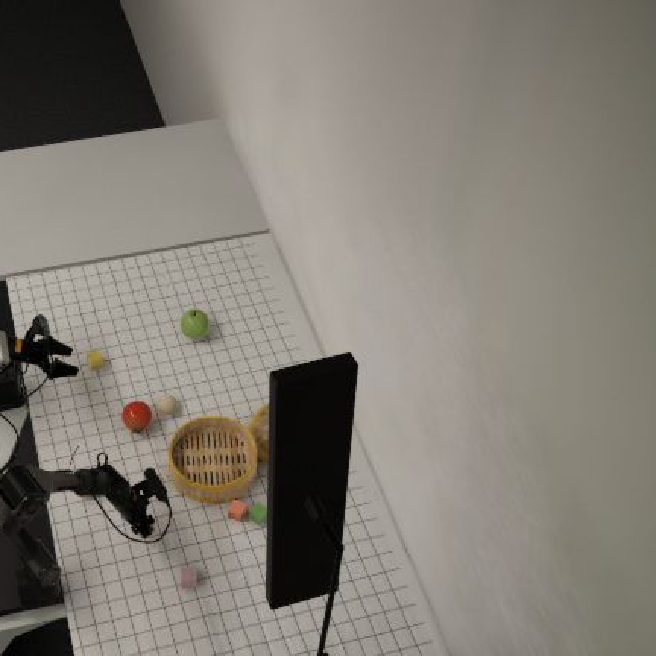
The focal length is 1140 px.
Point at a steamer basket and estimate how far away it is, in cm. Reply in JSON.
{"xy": [192, 489], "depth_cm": 275.6}
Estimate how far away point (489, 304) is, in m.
1.976
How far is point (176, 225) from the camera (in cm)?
346.9
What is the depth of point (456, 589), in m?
2.398
